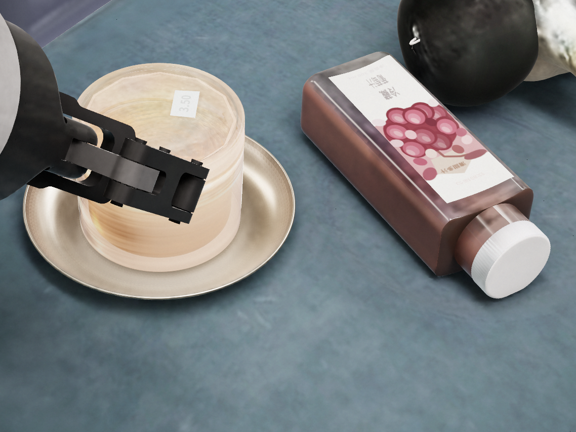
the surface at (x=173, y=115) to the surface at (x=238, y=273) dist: 85 millimetres
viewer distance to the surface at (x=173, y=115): 780 millimetres
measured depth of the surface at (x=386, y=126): 825 millimetres
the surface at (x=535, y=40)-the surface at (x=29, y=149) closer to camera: the surface at (x=29, y=149)
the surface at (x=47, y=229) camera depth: 812 millimetres
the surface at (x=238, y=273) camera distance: 795 millimetres
